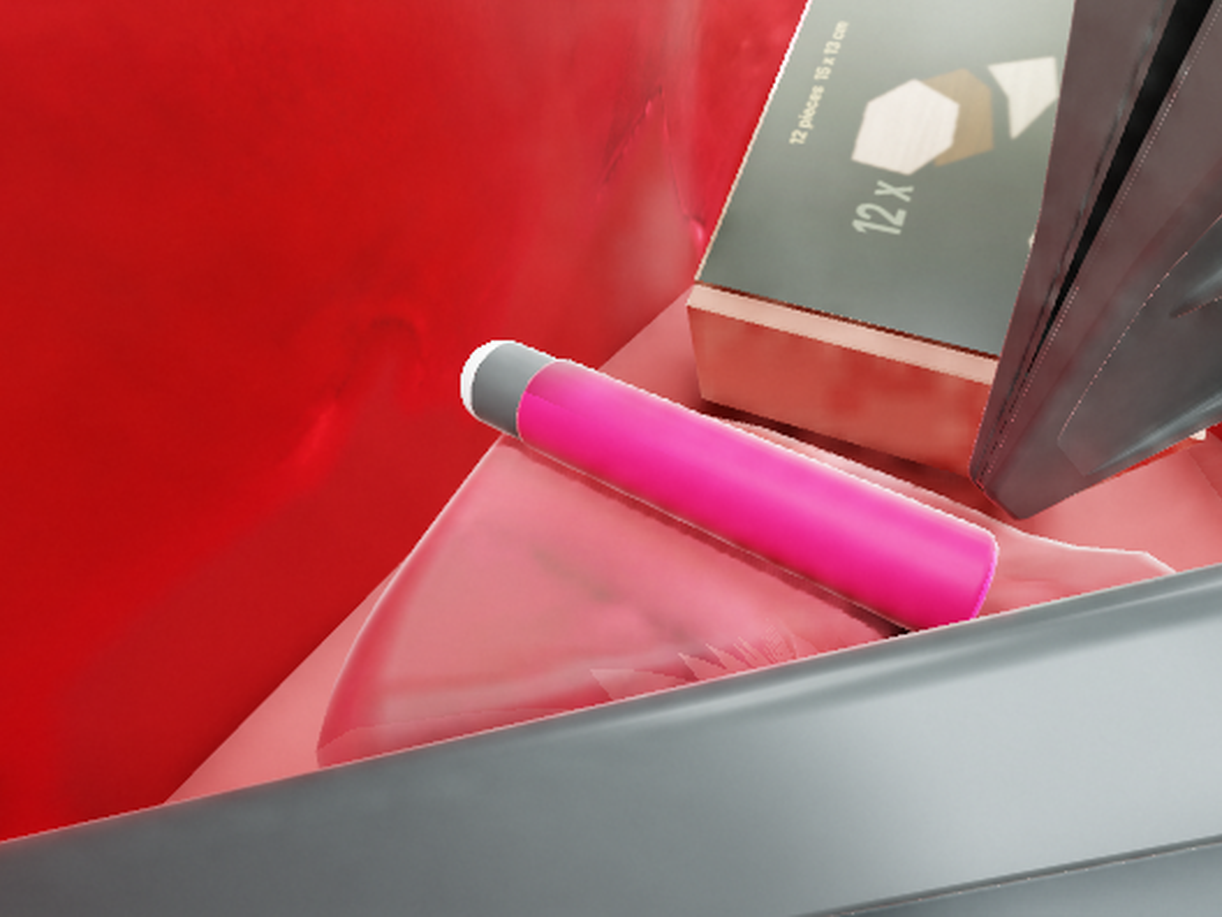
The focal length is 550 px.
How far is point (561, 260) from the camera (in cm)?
17.0
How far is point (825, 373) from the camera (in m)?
0.157
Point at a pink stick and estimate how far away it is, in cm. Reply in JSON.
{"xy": [794, 526], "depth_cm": 7.4}
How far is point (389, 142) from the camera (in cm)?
10.0
